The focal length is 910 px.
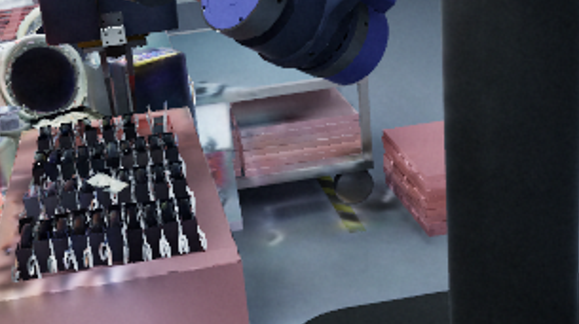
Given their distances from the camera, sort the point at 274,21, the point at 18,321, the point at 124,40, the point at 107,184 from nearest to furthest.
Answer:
the point at 274,21, the point at 18,321, the point at 107,184, the point at 124,40

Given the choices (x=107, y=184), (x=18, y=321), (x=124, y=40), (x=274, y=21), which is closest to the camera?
(x=274, y=21)

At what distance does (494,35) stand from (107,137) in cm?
46.1

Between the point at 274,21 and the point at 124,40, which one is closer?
the point at 274,21

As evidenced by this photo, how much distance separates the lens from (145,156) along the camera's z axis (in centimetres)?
99.4

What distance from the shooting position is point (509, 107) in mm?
1032

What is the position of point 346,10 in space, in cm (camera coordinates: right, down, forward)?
(4.2, -11.4, 68.5)

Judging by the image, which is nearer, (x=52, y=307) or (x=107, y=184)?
(x=52, y=307)

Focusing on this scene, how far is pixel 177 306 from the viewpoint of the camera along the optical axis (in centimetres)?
77.7

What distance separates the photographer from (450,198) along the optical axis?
1.13 m

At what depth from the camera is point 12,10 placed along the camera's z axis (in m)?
2.27

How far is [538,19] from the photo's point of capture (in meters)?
1.00

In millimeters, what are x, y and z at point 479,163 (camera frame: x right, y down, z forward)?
(218, 2, 1073)

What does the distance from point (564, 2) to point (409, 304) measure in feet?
2.12

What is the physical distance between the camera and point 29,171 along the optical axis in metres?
1.03

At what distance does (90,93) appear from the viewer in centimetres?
148.8

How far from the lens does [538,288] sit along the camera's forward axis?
111.2 centimetres

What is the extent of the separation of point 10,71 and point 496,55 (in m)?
0.76

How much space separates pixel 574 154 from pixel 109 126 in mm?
547

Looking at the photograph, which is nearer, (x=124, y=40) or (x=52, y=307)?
(x=52, y=307)

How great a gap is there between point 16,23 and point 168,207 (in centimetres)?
139.8

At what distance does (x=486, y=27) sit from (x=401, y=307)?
0.61 metres

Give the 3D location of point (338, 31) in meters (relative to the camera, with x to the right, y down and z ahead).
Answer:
(0.037, -0.101, 0.703)
